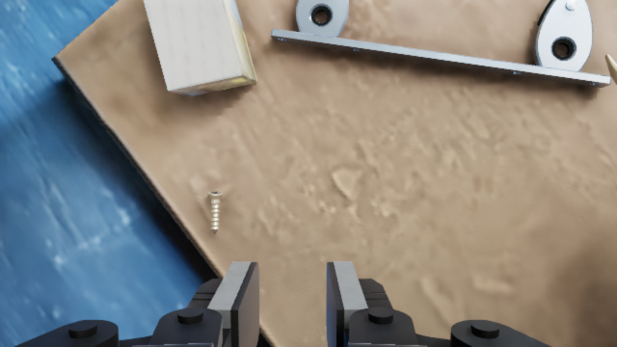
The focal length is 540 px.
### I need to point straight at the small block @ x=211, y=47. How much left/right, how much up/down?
3.3 centimetres to the left, 7.4 centimetres up.

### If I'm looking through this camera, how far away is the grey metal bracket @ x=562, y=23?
21.1 centimetres.

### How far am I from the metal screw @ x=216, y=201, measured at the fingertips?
9.7 centimetres.

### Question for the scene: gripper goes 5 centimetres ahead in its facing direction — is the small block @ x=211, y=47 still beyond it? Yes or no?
Yes.

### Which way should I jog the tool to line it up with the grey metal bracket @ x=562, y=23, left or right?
Right.

